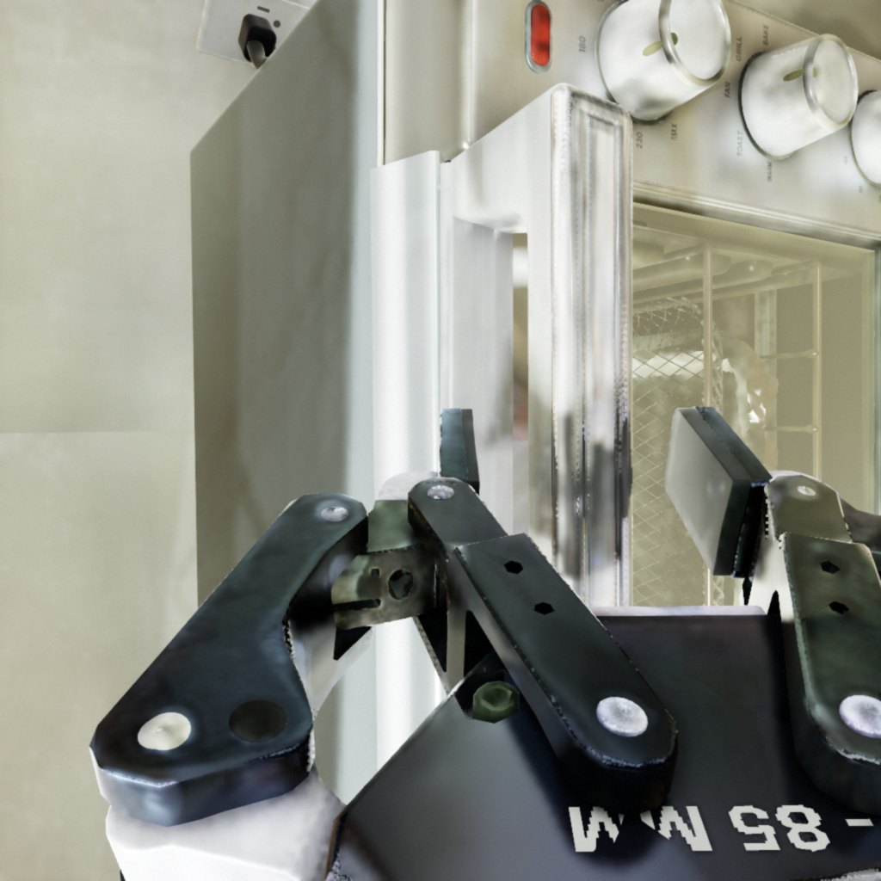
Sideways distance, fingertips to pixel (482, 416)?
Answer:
1.8 centimeters to the left
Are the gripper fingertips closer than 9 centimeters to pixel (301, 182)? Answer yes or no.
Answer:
no
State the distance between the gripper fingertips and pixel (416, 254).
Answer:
approximately 7.4 centimeters
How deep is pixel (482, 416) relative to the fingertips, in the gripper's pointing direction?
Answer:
approximately 3.2 centimeters
